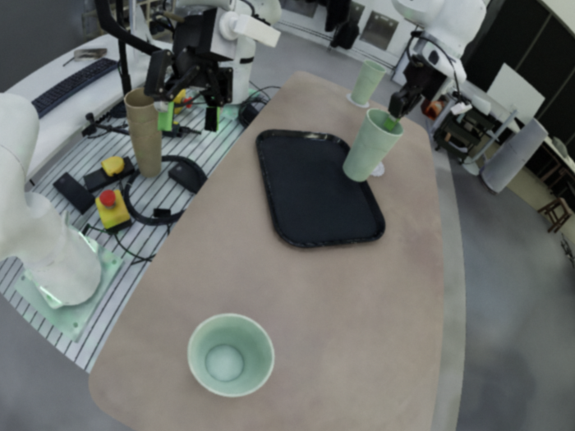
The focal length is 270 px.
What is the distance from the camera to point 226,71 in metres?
0.370

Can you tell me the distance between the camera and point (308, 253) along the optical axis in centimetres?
52.7

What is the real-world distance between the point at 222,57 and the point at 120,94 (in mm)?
726

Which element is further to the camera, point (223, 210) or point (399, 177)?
point (399, 177)

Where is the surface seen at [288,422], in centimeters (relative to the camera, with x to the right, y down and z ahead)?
(0.2, 32.2, 34.0)

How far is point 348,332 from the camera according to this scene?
0.452 metres

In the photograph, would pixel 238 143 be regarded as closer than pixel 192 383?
No

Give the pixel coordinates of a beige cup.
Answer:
(144,146)

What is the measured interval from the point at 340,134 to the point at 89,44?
4.441ft

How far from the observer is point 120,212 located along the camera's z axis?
553mm

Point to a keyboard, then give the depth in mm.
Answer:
(83, 76), 762 mm

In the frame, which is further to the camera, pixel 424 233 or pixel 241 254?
pixel 424 233

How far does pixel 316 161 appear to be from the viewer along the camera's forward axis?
2.239 ft

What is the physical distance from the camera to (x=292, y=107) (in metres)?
0.811

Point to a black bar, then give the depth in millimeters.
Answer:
(103, 180), 628 millimeters

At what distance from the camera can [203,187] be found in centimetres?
55.0

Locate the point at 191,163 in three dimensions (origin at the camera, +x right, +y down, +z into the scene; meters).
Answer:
(-0.274, -0.147, 0.741)

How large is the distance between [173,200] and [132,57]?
0.803m

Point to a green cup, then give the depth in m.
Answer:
(246, 351), 0.352 m

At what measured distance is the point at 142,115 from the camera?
516 millimetres

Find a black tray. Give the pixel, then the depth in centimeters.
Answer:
(314, 182), 63.6 centimeters

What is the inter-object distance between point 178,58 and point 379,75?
0.765m
